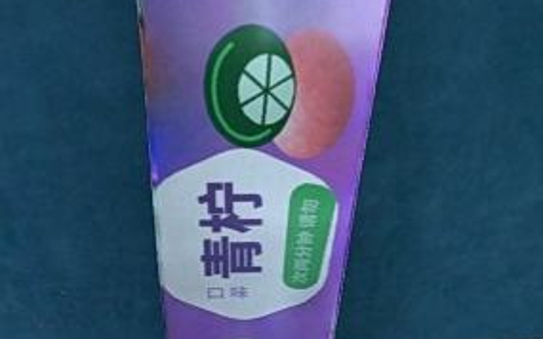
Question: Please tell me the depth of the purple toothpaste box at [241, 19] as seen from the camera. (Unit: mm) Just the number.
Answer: 122

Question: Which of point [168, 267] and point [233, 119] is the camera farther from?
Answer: point [168, 267]

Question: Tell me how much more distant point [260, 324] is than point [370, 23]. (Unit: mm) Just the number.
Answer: 44

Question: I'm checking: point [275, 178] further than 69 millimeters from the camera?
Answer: yes

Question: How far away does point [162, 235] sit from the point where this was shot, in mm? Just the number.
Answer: 150

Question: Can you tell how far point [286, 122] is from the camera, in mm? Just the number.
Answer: 135

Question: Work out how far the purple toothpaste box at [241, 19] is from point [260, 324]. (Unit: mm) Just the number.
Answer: 94

